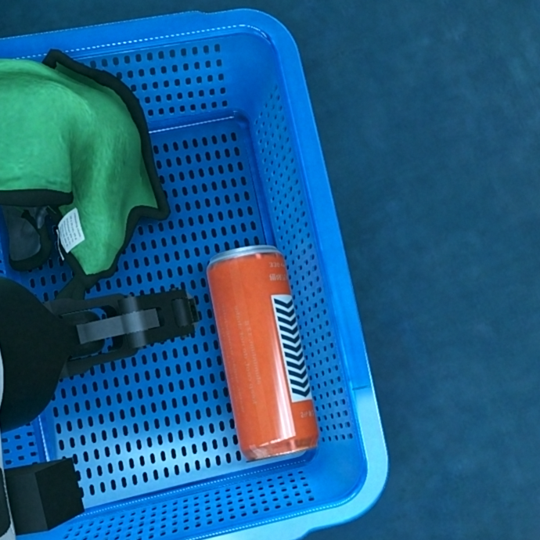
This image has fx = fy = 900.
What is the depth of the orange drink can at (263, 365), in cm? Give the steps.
Real size: about 14.7 cm
Endpoints: (240, 247), (282, 455)
Size in pixels = sqrt((282 - 240)^2 + (455 - 247)^2) = 212 px
Depth = focal length * real size / size in pixels = 900 * 14.7 / 212 = 62.4 cm
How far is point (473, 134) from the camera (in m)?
0.732
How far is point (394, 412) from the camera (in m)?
0.688
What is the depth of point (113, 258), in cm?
61.6
